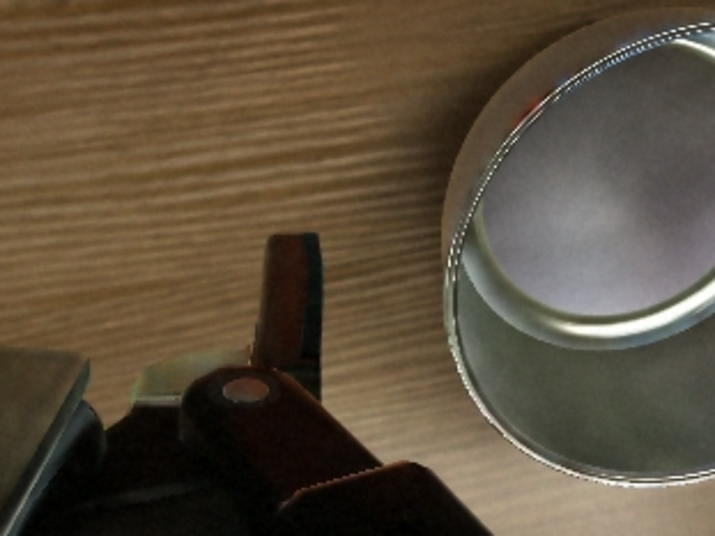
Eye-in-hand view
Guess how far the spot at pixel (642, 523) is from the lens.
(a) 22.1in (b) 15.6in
b
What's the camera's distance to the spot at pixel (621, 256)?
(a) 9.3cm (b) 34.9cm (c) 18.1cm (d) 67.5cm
b
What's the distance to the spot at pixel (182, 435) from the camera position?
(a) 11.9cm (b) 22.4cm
a
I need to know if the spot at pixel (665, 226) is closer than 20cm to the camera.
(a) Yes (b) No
b
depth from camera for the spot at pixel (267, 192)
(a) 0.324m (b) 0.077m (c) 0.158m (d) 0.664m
a
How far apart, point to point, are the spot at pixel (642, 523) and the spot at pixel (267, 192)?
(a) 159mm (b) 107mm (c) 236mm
a
